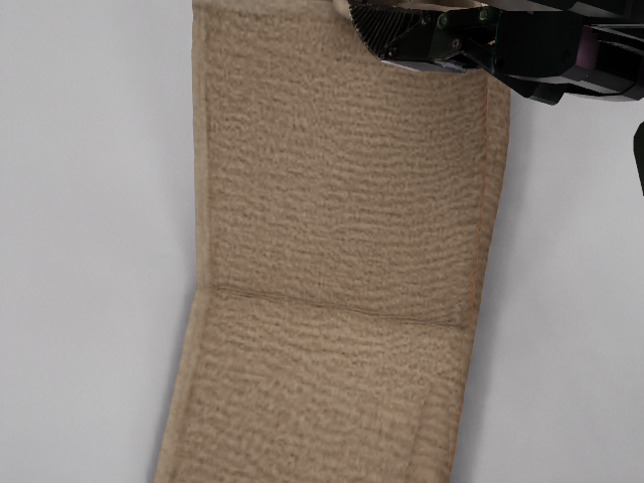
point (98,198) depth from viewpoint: 0.834 meters.
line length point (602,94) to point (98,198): 0.373 meters.
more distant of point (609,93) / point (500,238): Point (500,238).
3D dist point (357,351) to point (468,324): 0.067 meters.
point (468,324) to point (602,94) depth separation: 0.202 meters.
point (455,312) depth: 0.767 meters.
